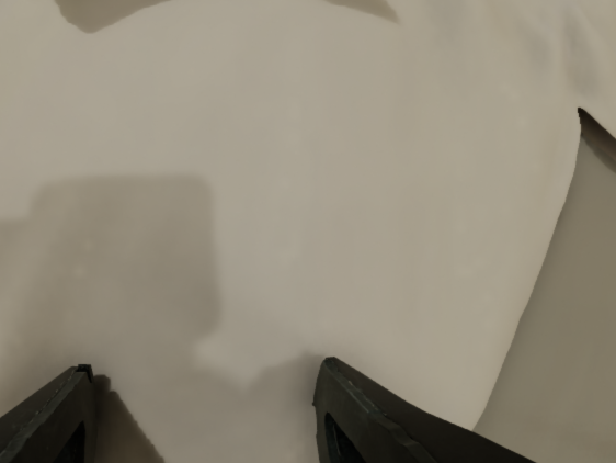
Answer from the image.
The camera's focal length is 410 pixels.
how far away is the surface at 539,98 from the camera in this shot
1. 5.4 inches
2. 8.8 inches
1
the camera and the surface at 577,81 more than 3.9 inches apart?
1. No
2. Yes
2
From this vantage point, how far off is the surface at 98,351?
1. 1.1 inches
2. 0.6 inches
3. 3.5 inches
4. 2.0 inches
3
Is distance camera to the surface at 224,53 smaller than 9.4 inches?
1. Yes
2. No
1
